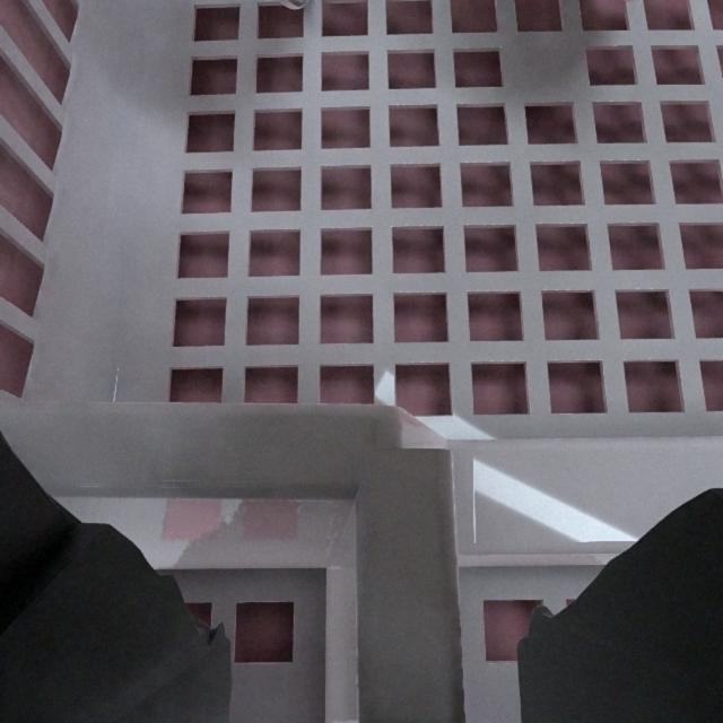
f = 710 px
**Question:** How do the surface at (455, 255) and the surface at (719, 569) compare, which is closer to the camera?
**Answer:** surface at (719, 569)

**Question:** Could you estimate how far the surface at (485, 305) is from the camera, in millimeters? Just the number.
**Answer:** 206

**Question:** What's the camera depth reading for the surface at (441, 129), in millimeters? Just the number.
**Answer:** 204

